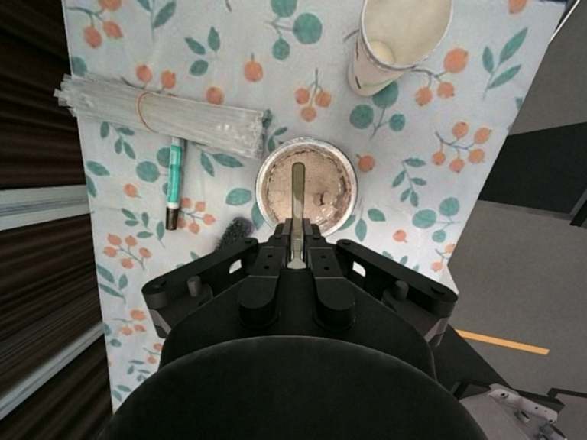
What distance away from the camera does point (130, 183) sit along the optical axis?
277 millimetres

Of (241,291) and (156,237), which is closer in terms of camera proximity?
(241,291)

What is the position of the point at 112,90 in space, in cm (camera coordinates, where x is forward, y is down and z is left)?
(21.5, -15.5, 21.6)

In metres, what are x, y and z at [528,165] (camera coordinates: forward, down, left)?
(0.334, -0.101, -0.436)

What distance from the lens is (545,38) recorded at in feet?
0.709

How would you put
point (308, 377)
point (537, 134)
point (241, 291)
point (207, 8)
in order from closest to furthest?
1. point (308, 377)
2. point (241, 291)
3. point (207, 8)
4. point (537, 134)

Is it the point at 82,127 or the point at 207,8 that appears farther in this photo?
the point at 82,127

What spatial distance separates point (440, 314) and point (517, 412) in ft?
1.803

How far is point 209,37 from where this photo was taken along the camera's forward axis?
226 millimetres

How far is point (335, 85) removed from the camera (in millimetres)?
235

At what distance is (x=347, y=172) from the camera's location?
0.228 meters

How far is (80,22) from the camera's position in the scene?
8.77 inches

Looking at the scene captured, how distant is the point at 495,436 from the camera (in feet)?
1.020

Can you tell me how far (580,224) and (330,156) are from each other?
1.268ft

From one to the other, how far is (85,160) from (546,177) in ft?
2.432

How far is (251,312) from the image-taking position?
5.5 centimetres

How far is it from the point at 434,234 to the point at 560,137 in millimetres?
276
